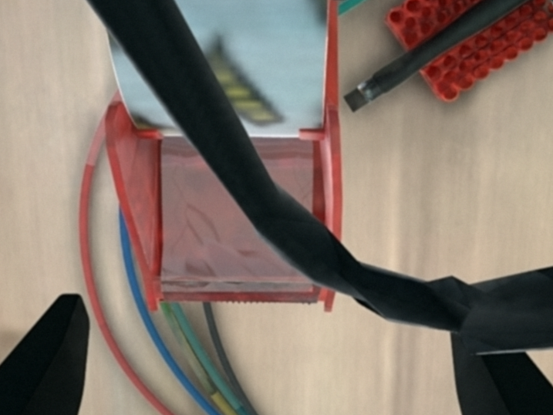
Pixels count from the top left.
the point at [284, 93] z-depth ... 0.150m.
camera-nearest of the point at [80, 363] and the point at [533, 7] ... The point at [80, 363].
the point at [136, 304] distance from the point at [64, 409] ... 0.196m.
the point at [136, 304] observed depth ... 0.315m.
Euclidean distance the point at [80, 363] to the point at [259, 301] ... 0.070m.
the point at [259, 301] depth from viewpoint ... 0.189m.
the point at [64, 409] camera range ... 0.121m.
